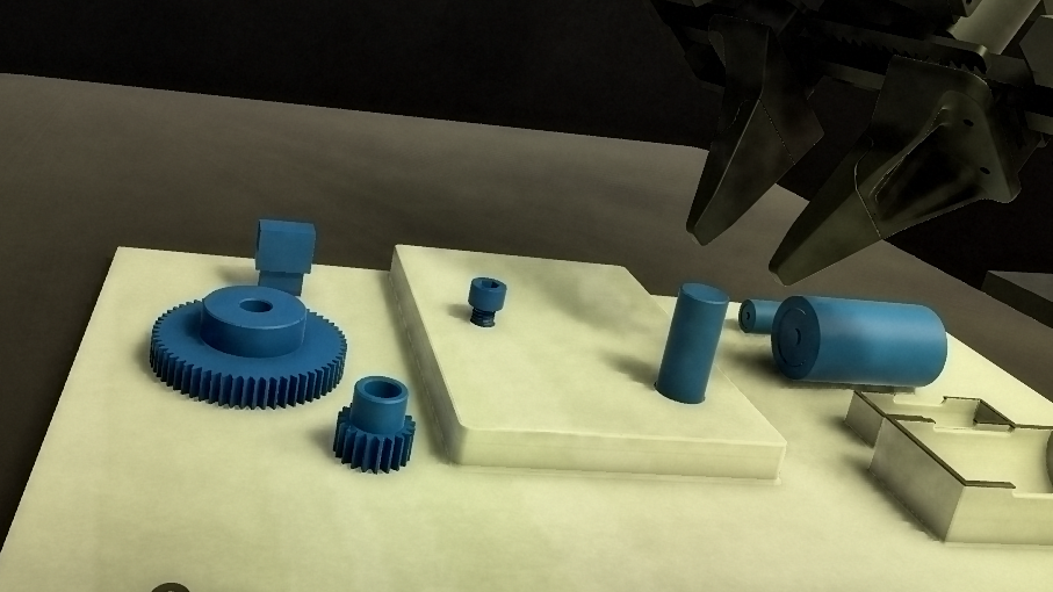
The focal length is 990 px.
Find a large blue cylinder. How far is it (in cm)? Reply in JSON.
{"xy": [913, 348], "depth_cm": 38.2}
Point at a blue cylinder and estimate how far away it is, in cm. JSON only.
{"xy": [679, 372], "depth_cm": 31.9}
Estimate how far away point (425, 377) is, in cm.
33.2
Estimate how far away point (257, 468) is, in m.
0.27
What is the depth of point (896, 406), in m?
0.36
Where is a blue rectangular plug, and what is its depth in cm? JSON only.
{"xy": [281, 262], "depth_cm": 37.5}
